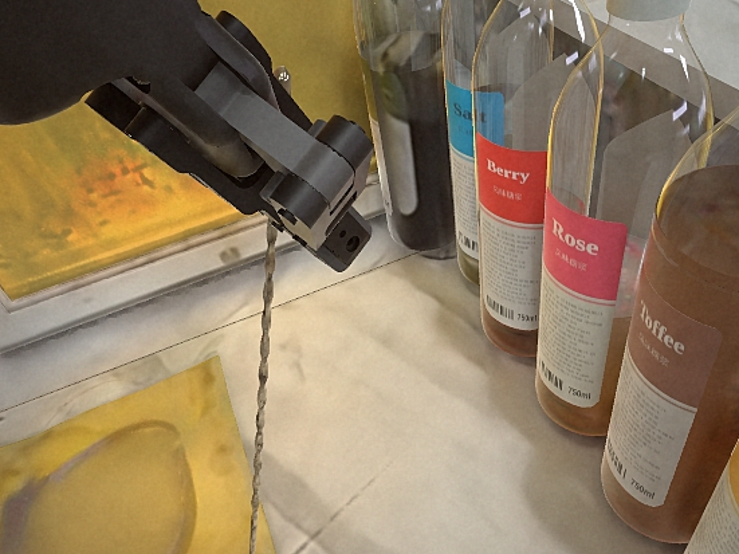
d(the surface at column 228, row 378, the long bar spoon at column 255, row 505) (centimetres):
22.0
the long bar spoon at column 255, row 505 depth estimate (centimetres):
28.3
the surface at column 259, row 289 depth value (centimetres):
56.3
